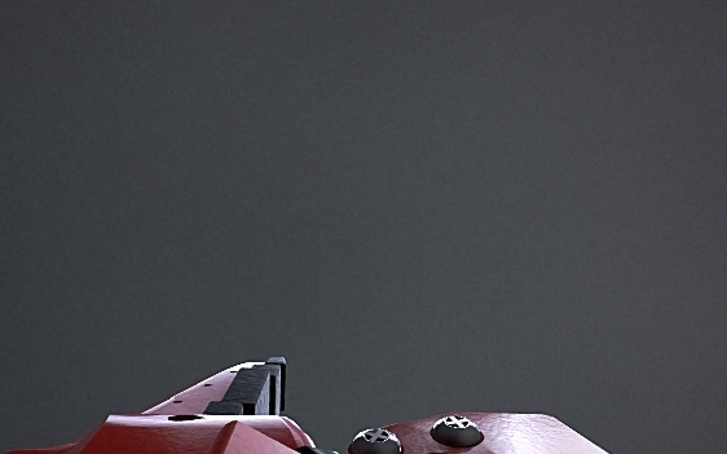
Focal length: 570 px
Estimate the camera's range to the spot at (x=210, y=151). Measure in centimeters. 202 centimetres.
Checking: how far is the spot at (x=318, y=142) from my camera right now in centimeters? 205 centimetres.
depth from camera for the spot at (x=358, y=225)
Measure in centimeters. 212 centimetres.
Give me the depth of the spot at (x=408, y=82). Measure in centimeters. 204 centimetres.
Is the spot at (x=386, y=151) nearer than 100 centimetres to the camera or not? No.
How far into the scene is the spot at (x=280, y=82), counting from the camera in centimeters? 200 centimetres.
